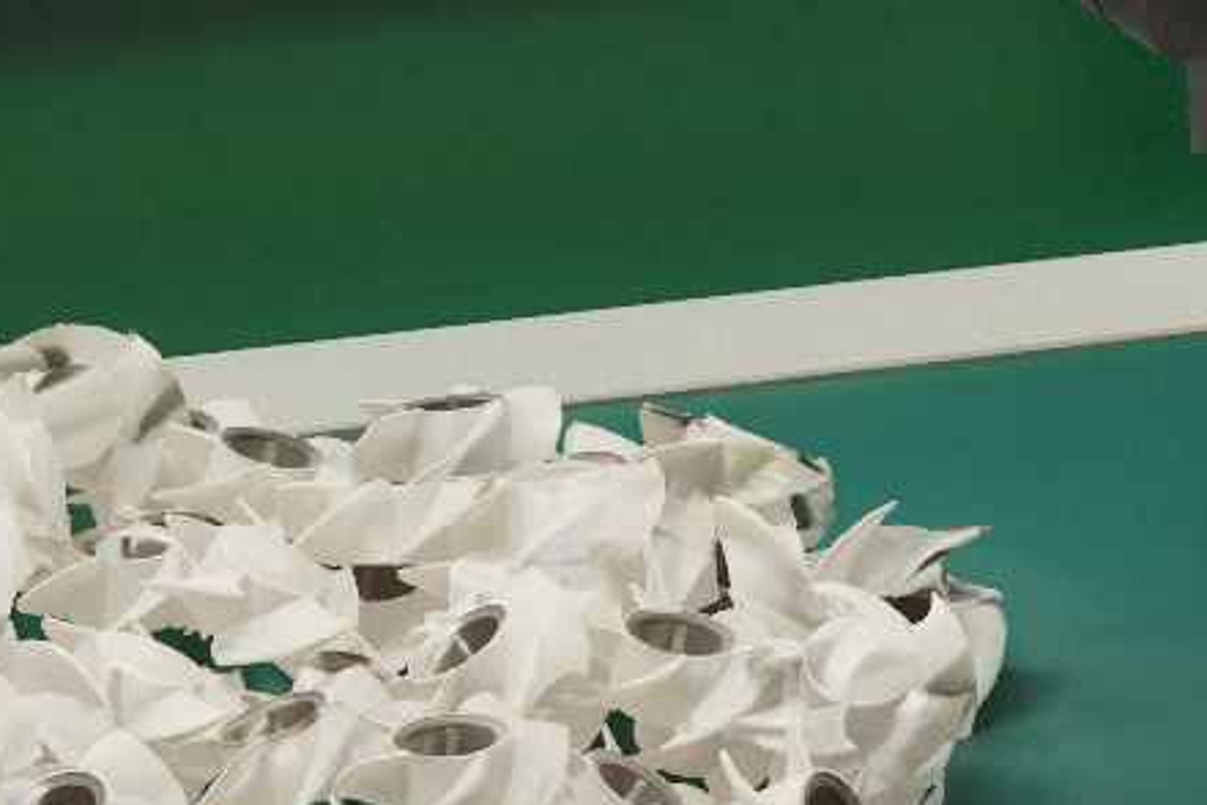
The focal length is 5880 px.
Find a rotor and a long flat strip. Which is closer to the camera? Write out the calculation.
Rotor: pixel (504, 773), depth ≈ 111.8 cm
Long flat strip: pixel (945, 324), depth ≈ 135.4 cm
Depths: 111.8 < 135.4
Answer: rotor
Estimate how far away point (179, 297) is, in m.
1.370
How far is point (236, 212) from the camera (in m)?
1.406
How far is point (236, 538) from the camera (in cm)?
118.8
